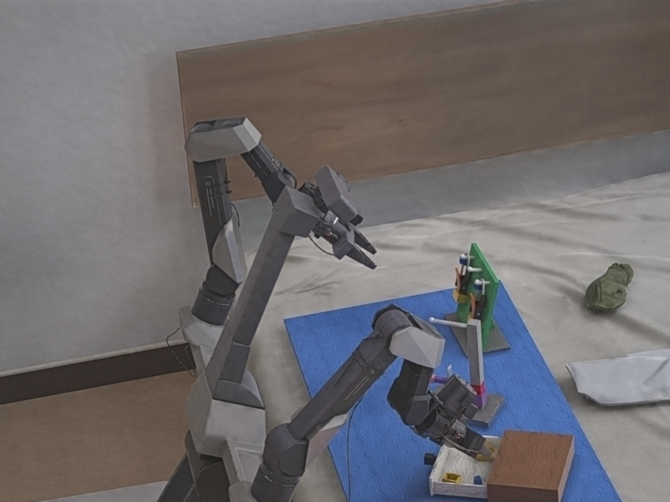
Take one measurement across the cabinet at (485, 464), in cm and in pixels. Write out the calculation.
Real size ≈ 29.4 cm
Opposite edges: (424, 459), (569, 473)
Size in the image = √((569 − 424)² + (473 − 459)²) = 146 px
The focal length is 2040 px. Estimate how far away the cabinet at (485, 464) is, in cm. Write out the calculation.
Depth = focal length × real size ÷ size in the image = 2040 × 29.4 ÷ 146 = 410.8 cm
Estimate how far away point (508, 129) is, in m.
5.00
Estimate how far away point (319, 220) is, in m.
4.22
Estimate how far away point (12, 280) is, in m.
5.02
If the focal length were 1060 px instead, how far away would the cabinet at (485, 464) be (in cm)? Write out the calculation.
Depth = focal length × real size ÷ size in the image = 1060 × 29.4 ÷ 146 = 213.5 cm
